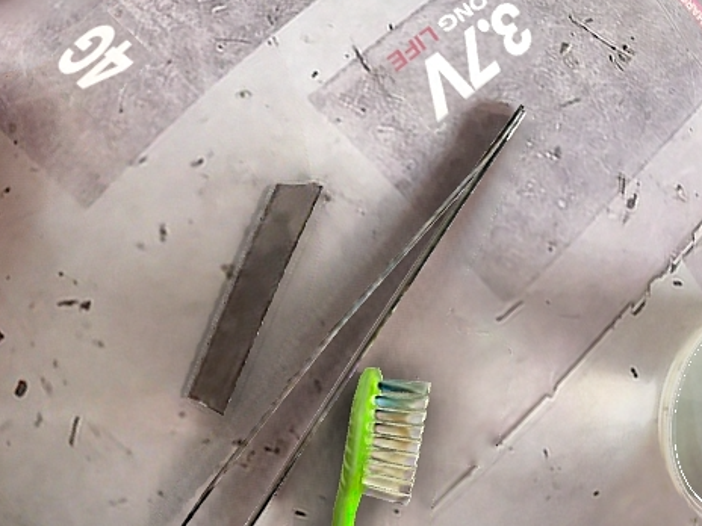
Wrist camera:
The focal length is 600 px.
The segment joining point (x=256, y=256) and the small dark metal blade @ (x=259, y=295) has a length of 1.0 centimetres.
Taking depth into account, the toothbrush @ (x=380, y=469) and the metal tweezers @ (x=506, y=133) are 8.6 centimetres apart.
The distance from the camera to point (x=419, y=235) is 13.9 centimetres.
The estimated distance from point (x=276, y=233) to point (x=375, y=422) is 5.1 centimetres.
Along the camera's viewing axis, the metal tweezers @ (x=506, y=133) is 14.3 centimetres out.
The distance separating point (x=419, y=235) and point (x=259, y=227) is roughly 3.8 centimetres.
Relative to the camera, the small dark metal blade @ (x=259, y=295) sits at a depth of 14.4 centimetres.
